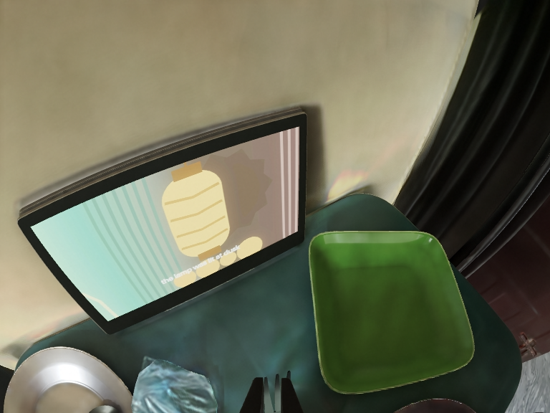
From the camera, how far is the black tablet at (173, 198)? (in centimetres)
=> 22 cm.
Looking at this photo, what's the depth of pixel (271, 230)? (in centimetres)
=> 31 cm.
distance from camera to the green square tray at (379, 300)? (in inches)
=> 13 in.
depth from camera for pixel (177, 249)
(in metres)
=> 0.25 m.
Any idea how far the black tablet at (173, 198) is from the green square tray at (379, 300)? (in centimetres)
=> 29 cm.
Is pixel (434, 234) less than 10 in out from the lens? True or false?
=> False.
